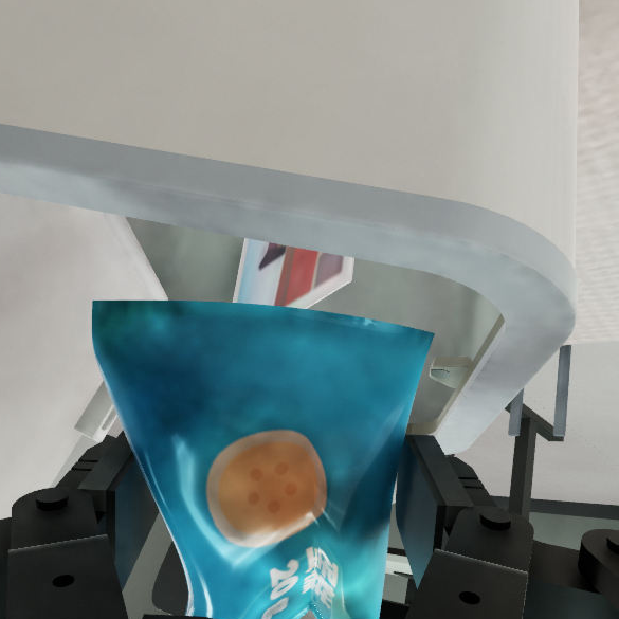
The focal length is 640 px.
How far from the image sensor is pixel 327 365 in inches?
5.20

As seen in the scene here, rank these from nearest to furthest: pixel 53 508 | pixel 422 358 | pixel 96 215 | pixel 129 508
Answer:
1. pixel 53 508
2. pixel 129 508
3. pixel 422 358
4. pixel 96 215

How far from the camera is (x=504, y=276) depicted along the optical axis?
0.099 metres

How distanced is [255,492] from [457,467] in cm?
4.5

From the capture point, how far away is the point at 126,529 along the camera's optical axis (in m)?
0.119

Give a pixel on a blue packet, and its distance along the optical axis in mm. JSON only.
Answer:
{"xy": [255, 435], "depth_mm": 119}

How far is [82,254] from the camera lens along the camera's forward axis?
0.171 m

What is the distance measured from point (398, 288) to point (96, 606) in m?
0.185

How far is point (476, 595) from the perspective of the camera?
0.076 m

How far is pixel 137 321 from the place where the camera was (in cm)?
12.4

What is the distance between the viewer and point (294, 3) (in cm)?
11.5

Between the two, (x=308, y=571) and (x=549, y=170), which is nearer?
(x=549, y=170)

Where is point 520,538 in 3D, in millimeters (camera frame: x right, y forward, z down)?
(33, 100, 36)

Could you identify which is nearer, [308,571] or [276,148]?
[276,148]

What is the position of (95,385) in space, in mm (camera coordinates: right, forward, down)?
(-69, 207, 25)

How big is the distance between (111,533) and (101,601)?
0.042 metres

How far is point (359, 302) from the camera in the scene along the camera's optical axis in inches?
9.45

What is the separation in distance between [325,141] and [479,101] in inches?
1.04
